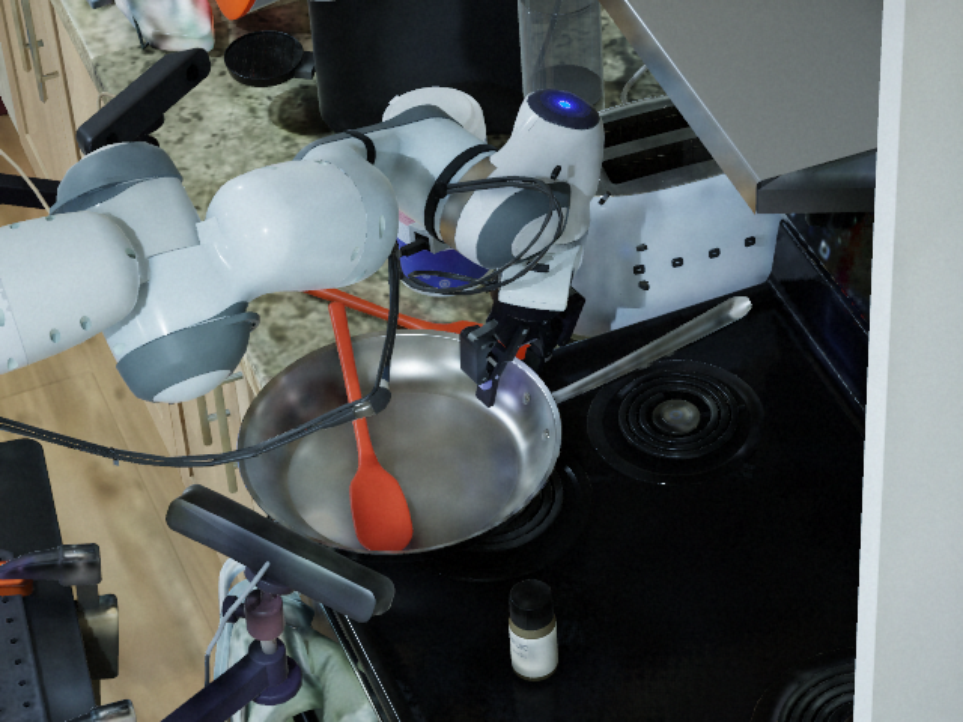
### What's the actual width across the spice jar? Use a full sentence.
For the spice jar, the width is 0.04 m.

